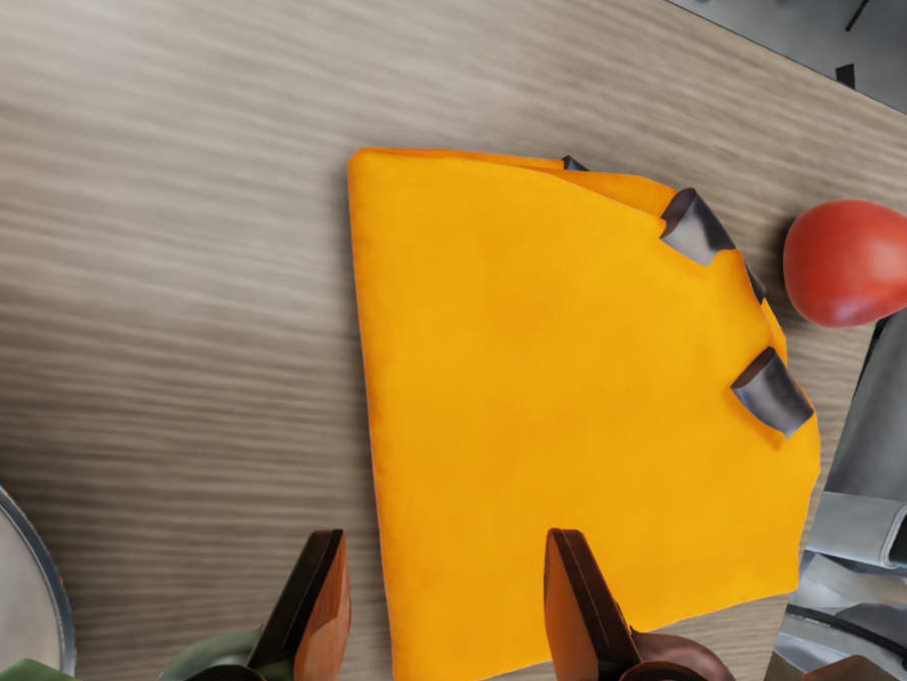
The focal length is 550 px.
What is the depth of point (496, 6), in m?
0.142
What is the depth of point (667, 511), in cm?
17.9
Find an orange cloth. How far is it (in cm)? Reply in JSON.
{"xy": [633, 324], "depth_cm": 15.5}
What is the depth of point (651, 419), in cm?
16.9
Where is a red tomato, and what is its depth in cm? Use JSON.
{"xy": [868, 252], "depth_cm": 16.3}
